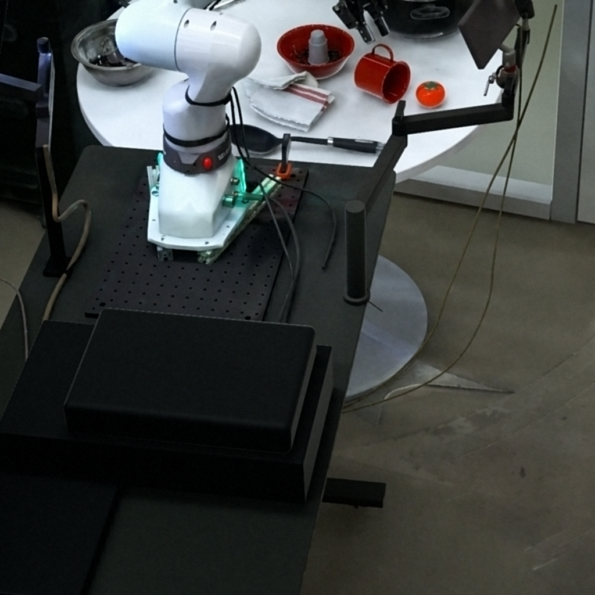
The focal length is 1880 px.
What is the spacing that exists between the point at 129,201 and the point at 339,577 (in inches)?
36.74

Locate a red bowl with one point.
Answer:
(336,38)

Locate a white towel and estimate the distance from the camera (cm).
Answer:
(271, 97), 385.1 cm

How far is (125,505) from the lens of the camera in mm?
2875

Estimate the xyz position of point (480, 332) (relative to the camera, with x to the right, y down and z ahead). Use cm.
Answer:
(42.9, 8.3, 441.9)

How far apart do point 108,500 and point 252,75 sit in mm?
1377

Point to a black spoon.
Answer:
(363, 148)

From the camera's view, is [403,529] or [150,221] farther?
[403,529]

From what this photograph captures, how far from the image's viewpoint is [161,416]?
281.1 cm

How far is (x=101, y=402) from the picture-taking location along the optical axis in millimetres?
2834

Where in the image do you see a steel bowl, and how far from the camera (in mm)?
(90, 56), 4005 mm

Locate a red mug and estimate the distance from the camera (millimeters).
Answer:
(389, 79), 3914 millimeters

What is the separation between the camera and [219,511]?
285.8cm

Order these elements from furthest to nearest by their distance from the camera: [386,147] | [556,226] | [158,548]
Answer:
[556,226] > [386,147] > [158,548]

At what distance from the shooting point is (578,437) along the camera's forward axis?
162.98 inches

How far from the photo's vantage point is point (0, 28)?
122.20 inches

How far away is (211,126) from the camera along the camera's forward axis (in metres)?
3.244

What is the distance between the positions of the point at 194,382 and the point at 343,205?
2.257 feet

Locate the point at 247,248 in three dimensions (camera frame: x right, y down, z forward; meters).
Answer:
(-0.088, -0.087, 3.330)

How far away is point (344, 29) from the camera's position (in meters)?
4.103

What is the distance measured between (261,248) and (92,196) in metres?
0.366

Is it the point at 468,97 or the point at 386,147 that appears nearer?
the point at 386,147
